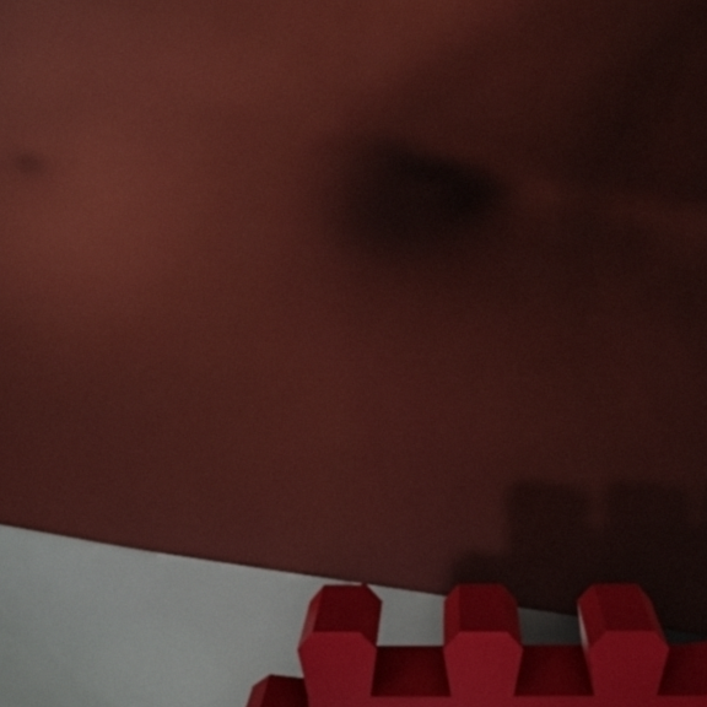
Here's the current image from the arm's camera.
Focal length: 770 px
The point at column 442, row 522 is at a depth of 0.100 m.
The point at column 197, row 63 lies at roughly 0.084 m from the camera.
From the viewpoint of this photo, the point at column 699, row 79 is 0.077 m away.
